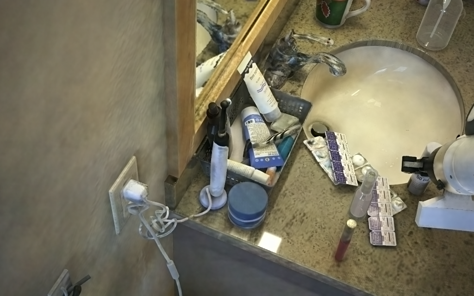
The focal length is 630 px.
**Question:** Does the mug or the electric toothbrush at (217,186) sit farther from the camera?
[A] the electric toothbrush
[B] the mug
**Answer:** [B]

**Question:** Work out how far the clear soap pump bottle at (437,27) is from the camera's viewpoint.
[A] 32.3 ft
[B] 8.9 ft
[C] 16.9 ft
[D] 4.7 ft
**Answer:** [D]

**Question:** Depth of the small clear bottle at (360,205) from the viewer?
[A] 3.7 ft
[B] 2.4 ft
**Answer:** [A]

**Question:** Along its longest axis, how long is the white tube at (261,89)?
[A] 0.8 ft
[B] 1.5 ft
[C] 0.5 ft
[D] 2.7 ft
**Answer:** [C]

